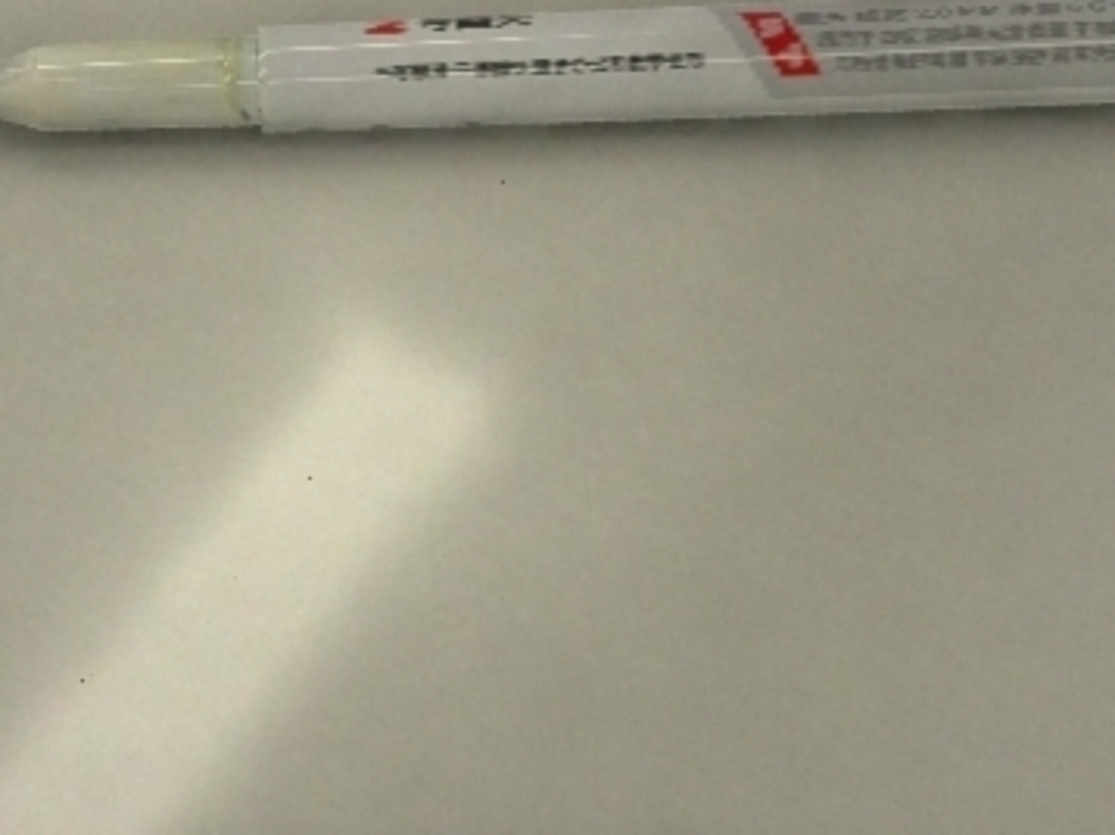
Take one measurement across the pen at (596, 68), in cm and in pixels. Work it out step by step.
Actual size ≈ 1.0 cm
Opposite edges: (594, 13), (599, 121)
Apparent size = √((599 - 594)² + (121 - 13)²) = 108 px
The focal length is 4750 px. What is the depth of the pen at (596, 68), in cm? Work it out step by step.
Distance from the camera = focal length · actual size / apparent size = 4750 · 1.0 / 108 = 44.0 cm
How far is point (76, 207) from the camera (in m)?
0.447
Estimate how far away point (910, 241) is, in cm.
44.7
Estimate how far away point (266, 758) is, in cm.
41.3
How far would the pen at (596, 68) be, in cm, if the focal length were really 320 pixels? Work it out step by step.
Distance from the camera = focal length · actual size / apparent size = 320 · 1.0 / 108 = 3.0 cm
